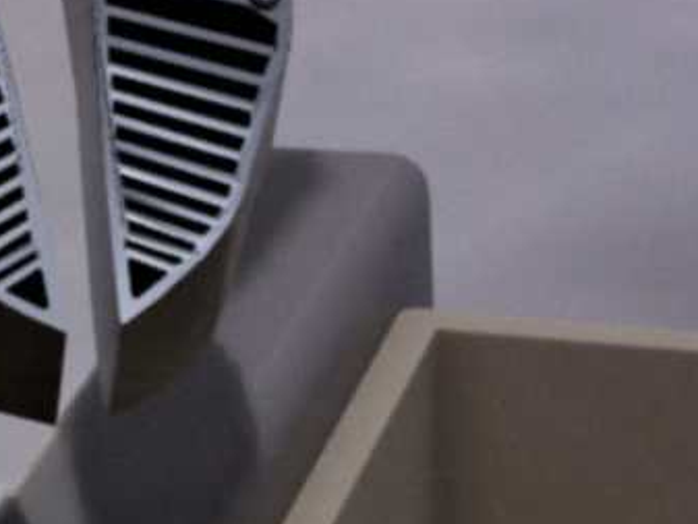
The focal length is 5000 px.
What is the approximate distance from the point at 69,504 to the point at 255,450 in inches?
1.16

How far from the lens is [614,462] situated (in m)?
0.686

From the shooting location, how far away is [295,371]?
0.641 metres

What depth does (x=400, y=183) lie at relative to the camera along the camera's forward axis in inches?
27.51

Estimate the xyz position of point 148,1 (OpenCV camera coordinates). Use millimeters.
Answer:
(-23, -30, 579)

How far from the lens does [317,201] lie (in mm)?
690

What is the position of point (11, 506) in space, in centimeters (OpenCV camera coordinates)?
(-4.1, 3.0, 60.3)

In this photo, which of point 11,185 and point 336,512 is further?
point 336,512

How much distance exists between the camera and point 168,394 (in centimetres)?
63.1

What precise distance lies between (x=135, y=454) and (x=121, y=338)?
2.41 inches

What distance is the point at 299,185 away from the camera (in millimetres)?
696

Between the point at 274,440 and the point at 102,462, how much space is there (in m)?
0.025

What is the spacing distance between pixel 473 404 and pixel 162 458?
3.32 inches

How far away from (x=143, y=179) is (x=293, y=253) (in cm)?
11.2

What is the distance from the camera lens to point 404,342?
68.0 centimetres

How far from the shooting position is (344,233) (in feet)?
2.229

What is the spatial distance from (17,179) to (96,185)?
1.4cm

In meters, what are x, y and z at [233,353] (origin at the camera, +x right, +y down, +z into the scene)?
(-0.015, 0.012, 0.643)

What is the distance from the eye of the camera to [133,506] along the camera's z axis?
1.972ft

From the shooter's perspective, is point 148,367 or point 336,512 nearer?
point 148,367
